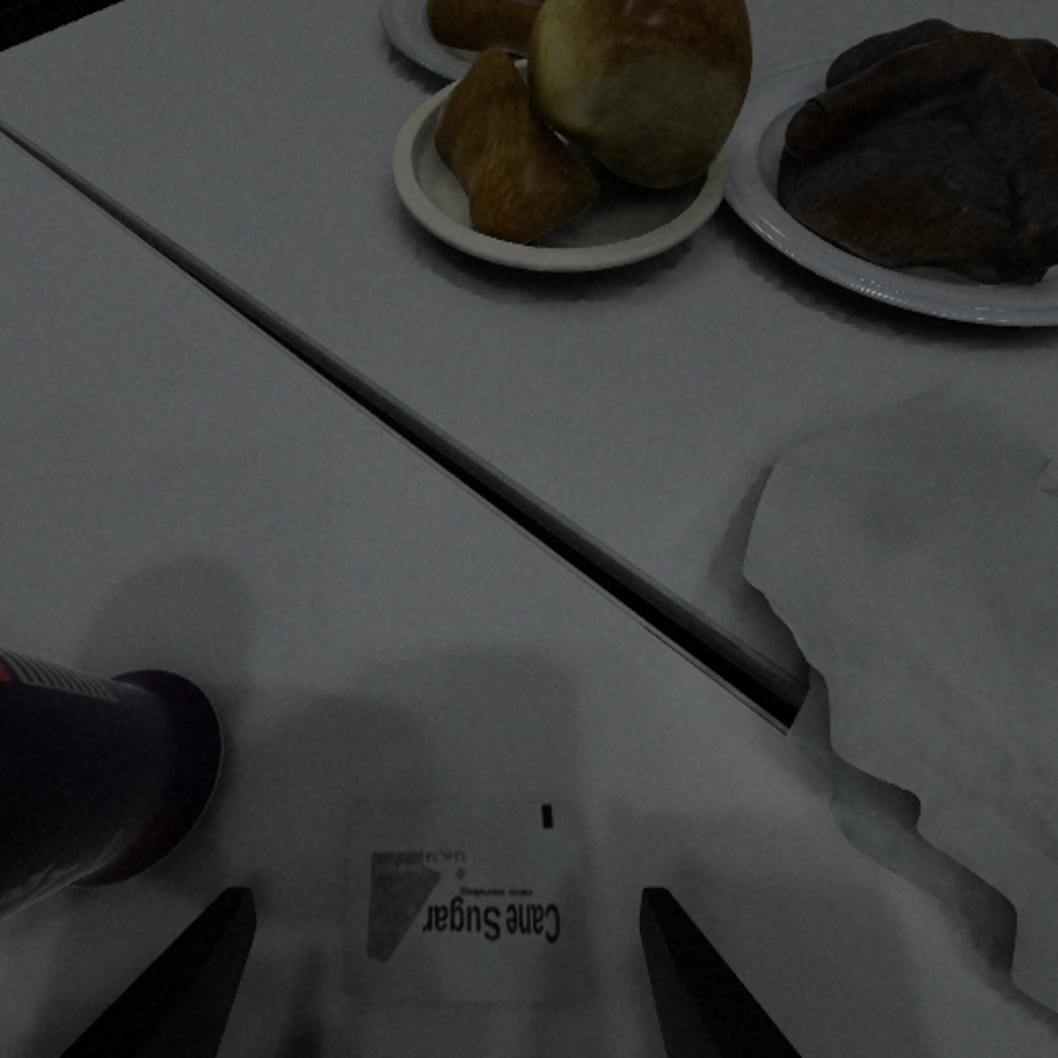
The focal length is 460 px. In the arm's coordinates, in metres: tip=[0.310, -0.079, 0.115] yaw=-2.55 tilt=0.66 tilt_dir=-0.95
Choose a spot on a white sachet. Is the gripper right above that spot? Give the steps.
White sachet: at (480, 933)
Going straight down, the gripper lands at: (458, 863)
Offset right in the image ≈ 0.005 m
Offset up in the image ≈ -0.013 m
Image right, in the arm's axes = (cos(yaw), sin(yaw)) = (cos(-2.55), sin(-2.55)) = (-0.830, -0.558)
Image up, in the arm's axes = (-sin(yaw), cos(yaw)) = (0.558, -0.830)
Move = offset right · image right + offset up · image up = 0.005 · (-0.830, -0.558) + (-0.013) · (0.558, -0.830) = (-0.011, 0.008) m
Goal = tip + move = (0.310, -0.079) + (-0.011, 0.008) = (0.299, -0.071) m
Length of the move = √((-0.011)² + 0.008²) = 0.014 m
Lined up (within 0.02 m)? 0.014 < 0.02, so yes
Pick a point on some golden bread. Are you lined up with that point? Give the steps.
Golden bread: at (628, 9)
Going straight down, the gripper lands at: (458, 863)
Offset right in the image ≈ 0.051 m
Offset up in the image ≈ 0.231 m
Image right, in the arm's axes = (cos(yaw), sin(yaw)) = (cos(-2.55), sin(-2.55)) = (-0.830, -0.558)
Image up, in the arm's axes = (-sin(yaw), cos(yaw)) = (0.558, -0.830)
Move = offset right · image right + offset up · image up = 0.051 · (-0.830, -0.558) + 0.231 · (0.558, -0.830) = (0.087, -0.220) m
Goal = tip + move = (0.310, -0.079) + (0.087, -0.220) = (0.397, -0.299) m
Length of the move = √(0.087² + (-0.220)²) = 0.237 m
Lined up (within 0.02 m)? 0.237 ≥ 0.02, so no
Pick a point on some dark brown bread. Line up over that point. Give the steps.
Dark brown bread: at (985, 189)
Going straight down, the gripper lands at: (458, 863)
Offset right in the image ≈ 0.190 m
Offset up in the image ≈ 0.210 m
Image right, in the arm's axes = (cos(yaw), sin(yaw)) = (cos(-2.55), sin(-2.55)) = (-0.830, -0.558)
Image up, in the arm's axes = (-sin(yaw), cos(yaw)) = (0.558, -0.830)
Move = offset right · image right + offset up · image up = 0.190 · (-0.830, -0.558) + 0.210 · (0.558, -0.830) = (-0.041, -0.280) m
Goal = tip + move = (0.310, -0.079) + (-0.041, -0.280) = (0.269, -0.359) m
Length of the move = √((-0.041)² + (-0.280)²) = 0.283 m
Lined up before the move (within 0.02 m)? 0.283 ≥ 0.02, so no
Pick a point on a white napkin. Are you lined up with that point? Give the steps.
White napkin: at (1026, 657)
Going straight down, the gripper lands at: (458, 863)
Offset right in the image ≈ 0.152 m
Offset up in the image ≈ 0.046 m
Image right, in the arm's axes = (cos(yaw), sin(yaw)) = (cos(-2.55), sin(-2.55)) = (-0.830, -0.558)
Image up, in the arm's axes = (-sin(yaw), cos(yaw)) = (0.558, -0.830)
Move = offset right · image right + offset up · image up = 0.152 · (-0.830, -0.558) + 0.046 · (0.558, -0.830) = (-0.100, -0.123) m
Goal = tip + move = (0.310, -0.079) + (-0.100, -0.123) = (0.210, -0.202) m
Length of the move = √((-0.100)² + (-0.123)²) = 0.159 m
Lined up (within 0.02 m)? 0.159 ≥ 0.02, so no
